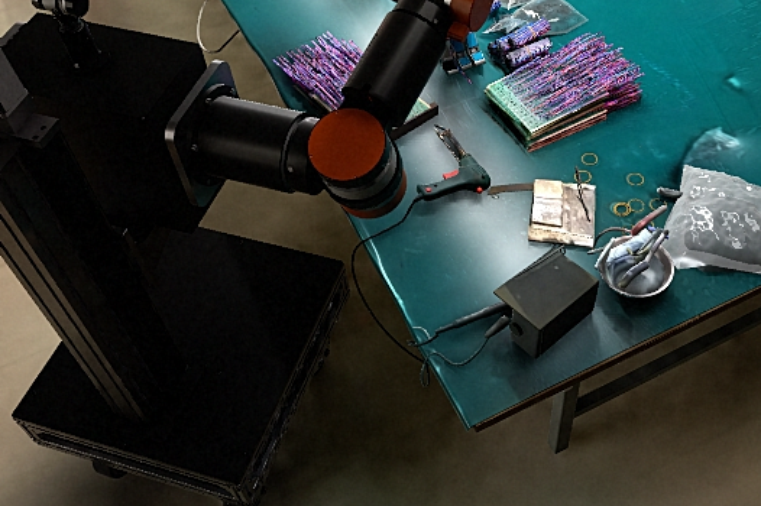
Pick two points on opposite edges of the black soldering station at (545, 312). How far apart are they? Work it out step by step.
Physical span ≈ 13.5 cm
Opposite edges: (514, 276), (564, 335)
Span in the image = √((564 − 514)² + (335 − 276)²) = 77 px
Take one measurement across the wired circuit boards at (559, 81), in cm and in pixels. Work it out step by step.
Physical span ≈ 25.5 cm
Opposite edges: (507, 108), (611, 56)
Span in the image = √((611 − 507)² + (108 − 56)²) = 116 px
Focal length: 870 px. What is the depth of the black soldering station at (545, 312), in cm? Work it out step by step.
Depth = focal length × physical span ÷ span in the image = 870 × 13.5 ÷ 77 = 152.5 cm
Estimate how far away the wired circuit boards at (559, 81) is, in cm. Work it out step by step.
Depth = focal length × physical span ÷ span in the image = 870 × 25.5 ÷ 116 = 191.2 cm
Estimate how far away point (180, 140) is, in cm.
132.9
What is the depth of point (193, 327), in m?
1.91
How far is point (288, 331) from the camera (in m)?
1.90
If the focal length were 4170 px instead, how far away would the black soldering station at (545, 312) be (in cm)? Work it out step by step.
Depth = focal length × physical span ÷ span in the image = 4170 × 13.5 ÷ 77 = 731.1 cm
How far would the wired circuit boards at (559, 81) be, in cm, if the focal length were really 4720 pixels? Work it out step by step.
Depth = focal length × physical span ÷ span in the image = 4720 × 25.5 ÷ 116 = 1037.6 cm
